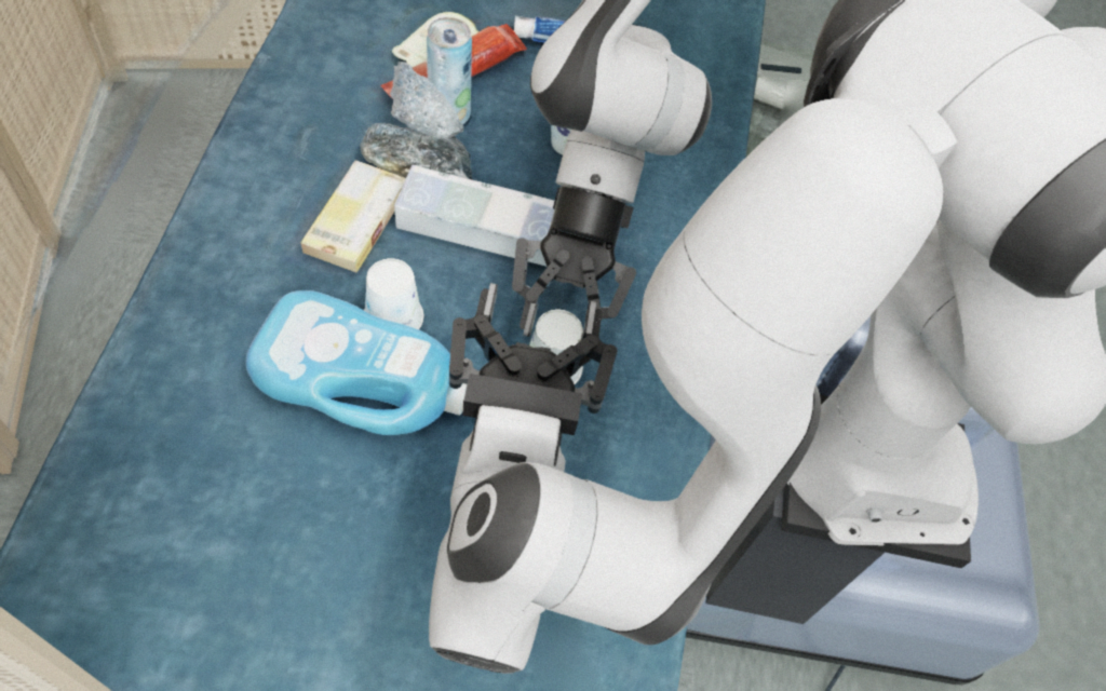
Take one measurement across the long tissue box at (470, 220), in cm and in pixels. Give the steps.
Actual span ≈ 8.1 cm
Edges: (464, 244), (480, 182)
Span in the image = √((480 − 464)² + (244 − 182)²) = 64 px
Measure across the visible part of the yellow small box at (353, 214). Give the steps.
Actual span ≈ 7.7 cm
Edges: (329, 199), (381, 232)
Span in the image = √((381 − 329)² + (232 − 199)²) = 62 px
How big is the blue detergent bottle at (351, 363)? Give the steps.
Actual span ≈ 21.9 cm
Edges: (258, 331), (445, 397)
Span in the image = √((445 − 258)² + (397 − 331)²) = 198 px
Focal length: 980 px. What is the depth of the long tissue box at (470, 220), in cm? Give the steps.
Depth = focal length × actual span / span in the image = 980 × 8.1 / 64 = 124.0 cm
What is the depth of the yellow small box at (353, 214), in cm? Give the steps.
Depth = focal length × actual span / span in the image = 980 × 7.7 / 62 = 121.7 cm
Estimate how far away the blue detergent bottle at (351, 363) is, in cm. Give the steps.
Depth = focal length × actual span / span in the image = 980 × 21.9 / 198 = 108.4 cm
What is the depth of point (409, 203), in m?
1.208
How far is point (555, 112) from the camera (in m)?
0.924
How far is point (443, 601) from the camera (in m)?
0.719
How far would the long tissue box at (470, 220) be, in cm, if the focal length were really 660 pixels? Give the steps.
Depth = focal length × actual span / span in the image = 660 × 8.1 / 64 = 83.5 cm
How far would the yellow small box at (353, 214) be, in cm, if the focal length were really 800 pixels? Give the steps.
Depth = focal length × actual span / span in the image = 800 × 7.7 / 62 = 99.4 cm
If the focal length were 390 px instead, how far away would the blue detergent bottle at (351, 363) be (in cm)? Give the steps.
Depth = focal length × actual span / span in the image = 390 × 21.9 / 198 = 43.1 cm
